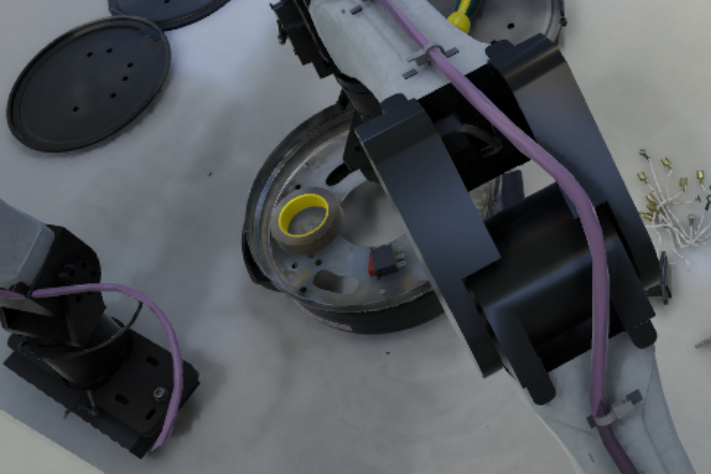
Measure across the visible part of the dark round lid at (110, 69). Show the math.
Real size ≈ 21.3 cm
Edges: (10, 130), (166, 36)
Size in pixels = √((166 − 10)² + (130 − 36)²) = 182 px
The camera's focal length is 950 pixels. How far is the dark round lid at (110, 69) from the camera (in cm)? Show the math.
Distance = focal length × real size / size in pixels = 950 × 21.3 / 182 = 111.2 cm
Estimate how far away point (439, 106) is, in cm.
40.9
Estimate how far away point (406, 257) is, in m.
0.83
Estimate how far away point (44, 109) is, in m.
1.13
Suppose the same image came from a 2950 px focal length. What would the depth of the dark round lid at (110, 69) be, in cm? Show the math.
Distance = focal length × real size / size in pixels = 2950 × 21.3 / 182 = 345.2 cm
